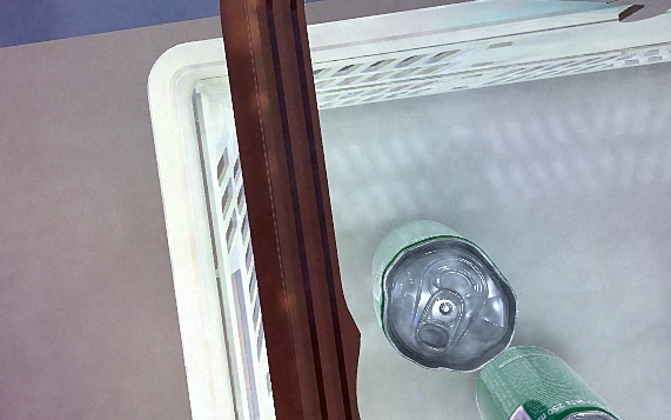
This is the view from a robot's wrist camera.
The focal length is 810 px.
What's the camera depth reading for the surface at [387, 25]? No need to be exact.
roughly 24 cm
Who's closer to the camera, the surface at [396, 215] or the surface at [448, 47]?
the surface at [448, 47]
Is the green drink can at [438, 301] less than 40 cm from the camera?
yes
